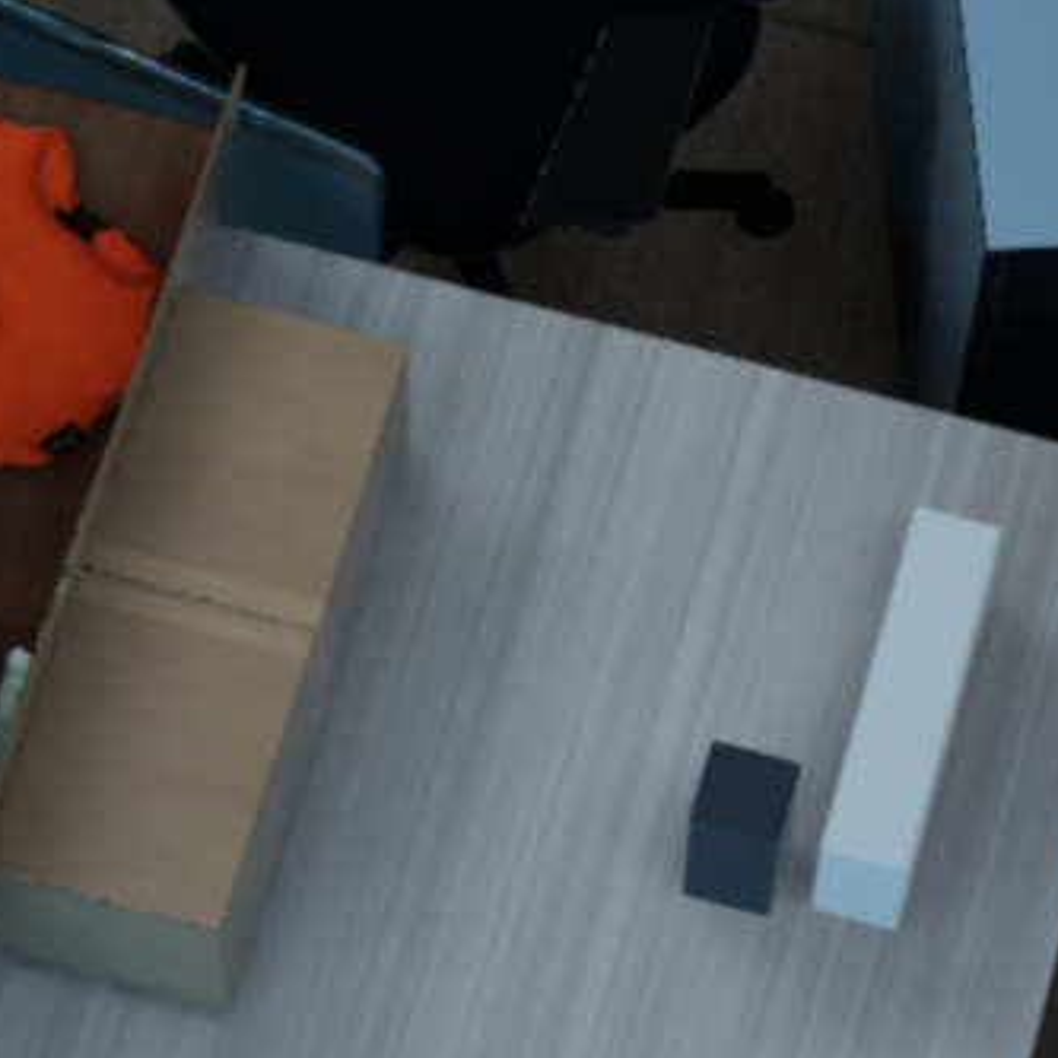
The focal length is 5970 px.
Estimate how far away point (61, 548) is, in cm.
456.1
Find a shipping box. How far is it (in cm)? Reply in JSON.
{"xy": [93, 834], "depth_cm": 438.7}
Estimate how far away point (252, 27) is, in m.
4.990
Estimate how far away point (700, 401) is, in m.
4.755
